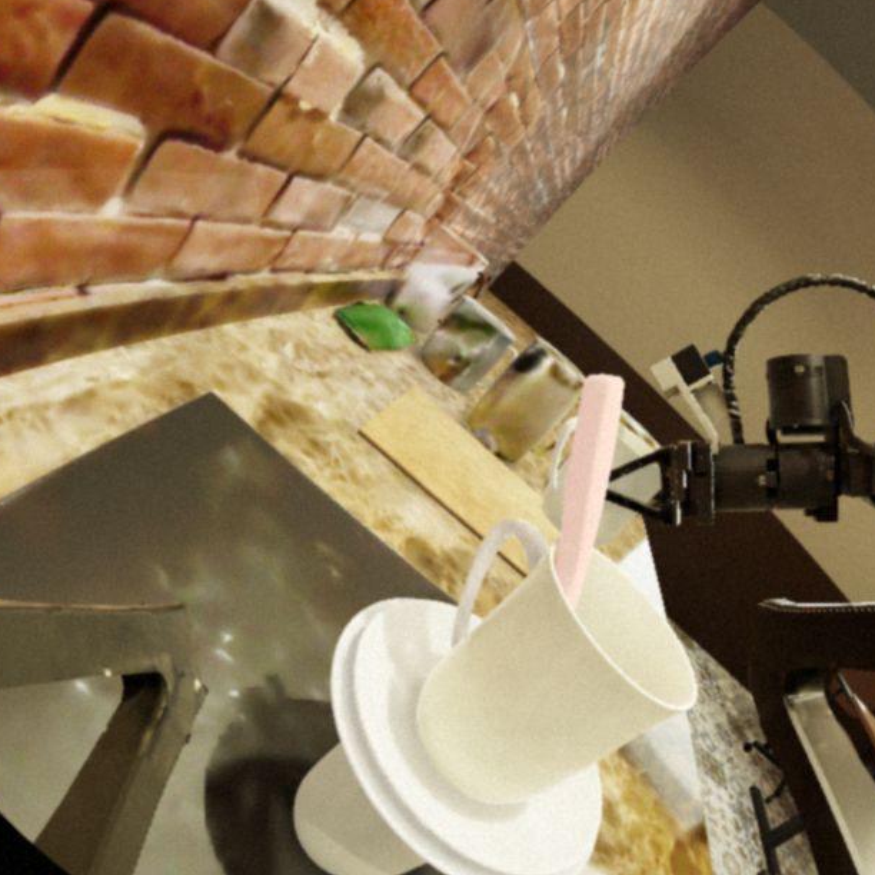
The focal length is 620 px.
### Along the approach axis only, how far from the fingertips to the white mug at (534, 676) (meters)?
0.113 m

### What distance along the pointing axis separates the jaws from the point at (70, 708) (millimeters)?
142 mm

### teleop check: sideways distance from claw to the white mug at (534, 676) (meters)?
Right 0.024 m

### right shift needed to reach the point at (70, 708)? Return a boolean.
False

